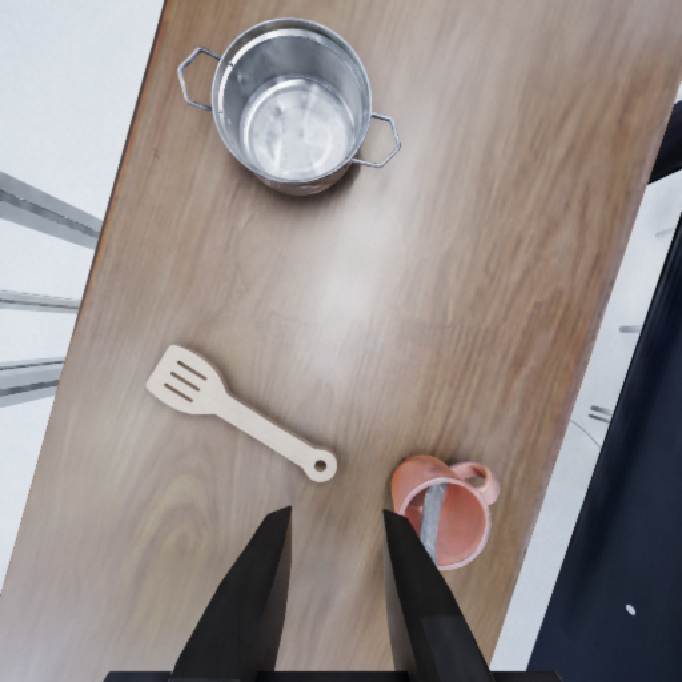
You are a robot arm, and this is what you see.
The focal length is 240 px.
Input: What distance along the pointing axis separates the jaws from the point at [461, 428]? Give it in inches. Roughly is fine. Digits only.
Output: 4
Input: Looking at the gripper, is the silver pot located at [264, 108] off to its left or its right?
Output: left
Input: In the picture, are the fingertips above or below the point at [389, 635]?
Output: above
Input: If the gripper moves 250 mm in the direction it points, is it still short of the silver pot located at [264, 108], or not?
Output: no
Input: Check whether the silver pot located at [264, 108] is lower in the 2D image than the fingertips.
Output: no
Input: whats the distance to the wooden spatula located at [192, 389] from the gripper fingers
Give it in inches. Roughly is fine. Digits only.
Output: 6
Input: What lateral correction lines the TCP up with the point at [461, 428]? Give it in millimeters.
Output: 99 to the right
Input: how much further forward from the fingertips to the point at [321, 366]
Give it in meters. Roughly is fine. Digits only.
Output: 0.10
